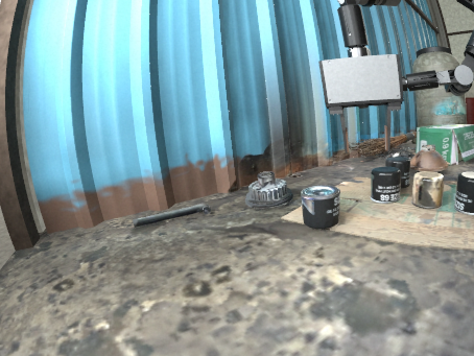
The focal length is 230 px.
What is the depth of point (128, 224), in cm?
46.1
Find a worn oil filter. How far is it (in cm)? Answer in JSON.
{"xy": [429, 189], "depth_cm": 35.1}
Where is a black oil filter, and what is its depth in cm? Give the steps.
Position in the image: (322, 216)
Edges: (301, 207), (340, 207)
Apparent size = 340 - 301 = 39 px
Real size ~ 6.4 cm
Depth = focal length * real size / apparent size = 230 * 6.4 / 39 = 37.7 cm
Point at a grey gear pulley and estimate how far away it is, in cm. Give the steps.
Position in the image: (273, 198)
Edges: (249, 190), (291, 190)
Apparent size = 291 - 249 = 42 px
Real size ~ 10.0 cm
Depth = focal length * real size / apparent size = 230 * 10.0 / 42 = 54.8 cm
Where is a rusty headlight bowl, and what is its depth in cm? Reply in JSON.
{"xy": [422, 161], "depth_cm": 59.4}
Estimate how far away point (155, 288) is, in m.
0.244
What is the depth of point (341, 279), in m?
0.238
